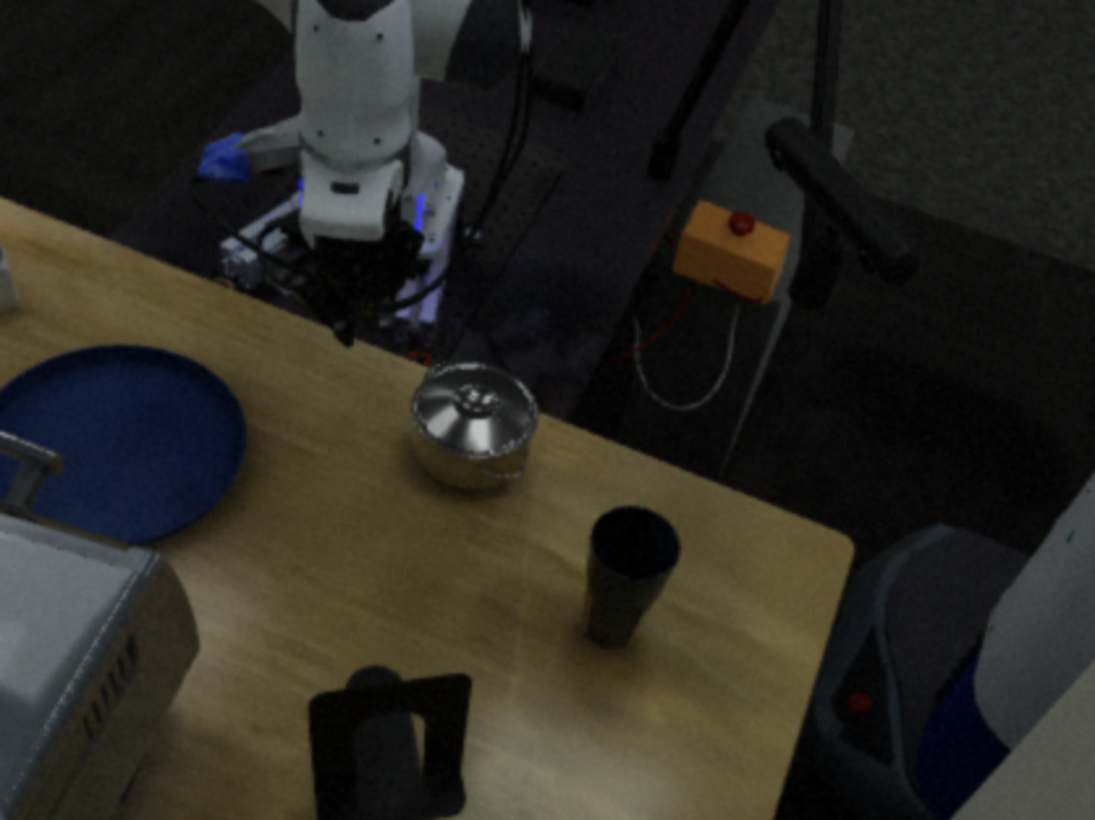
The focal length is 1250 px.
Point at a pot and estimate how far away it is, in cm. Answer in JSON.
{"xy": [467, 475], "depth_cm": 118.3}
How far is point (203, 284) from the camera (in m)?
1.334
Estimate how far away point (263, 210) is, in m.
1.534
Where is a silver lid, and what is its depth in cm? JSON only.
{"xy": [504, 417], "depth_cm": 118.5}
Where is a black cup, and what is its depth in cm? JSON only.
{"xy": [622, 601], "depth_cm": 103.3}
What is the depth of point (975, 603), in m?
1.809
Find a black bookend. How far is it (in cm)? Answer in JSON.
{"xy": [370, 758], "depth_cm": 101.3}
